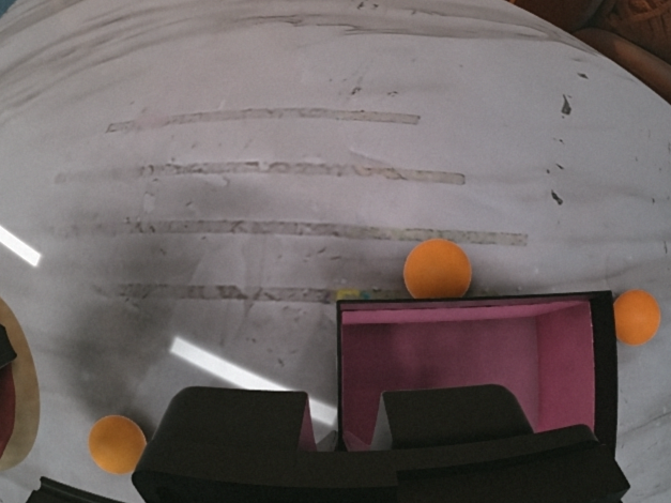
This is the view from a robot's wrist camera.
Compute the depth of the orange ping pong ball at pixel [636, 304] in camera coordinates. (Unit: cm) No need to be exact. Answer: 19
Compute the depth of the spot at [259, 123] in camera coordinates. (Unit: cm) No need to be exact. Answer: 26
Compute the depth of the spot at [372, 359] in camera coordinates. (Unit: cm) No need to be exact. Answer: 19
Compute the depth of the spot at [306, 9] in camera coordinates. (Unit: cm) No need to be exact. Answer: 29
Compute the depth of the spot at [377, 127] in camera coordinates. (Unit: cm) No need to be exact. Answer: 25
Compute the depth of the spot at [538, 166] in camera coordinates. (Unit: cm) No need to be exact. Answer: 25
